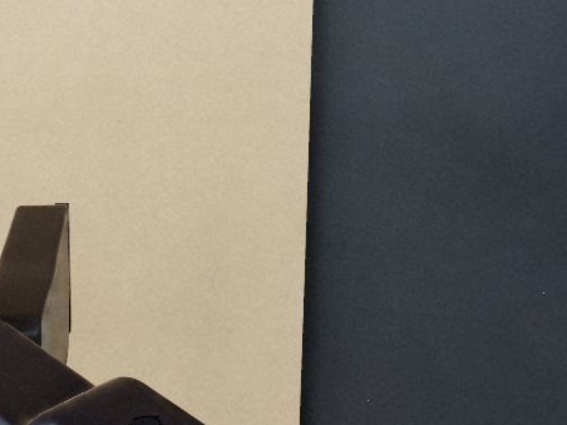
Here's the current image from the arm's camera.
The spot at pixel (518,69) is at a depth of twelve inches.
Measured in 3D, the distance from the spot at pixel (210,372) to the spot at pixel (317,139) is three inches.
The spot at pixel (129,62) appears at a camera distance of eleven inches.
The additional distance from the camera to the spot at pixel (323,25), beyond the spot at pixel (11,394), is eight inches.
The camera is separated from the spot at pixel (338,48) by twelve inches.
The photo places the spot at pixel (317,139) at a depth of twelve inches.
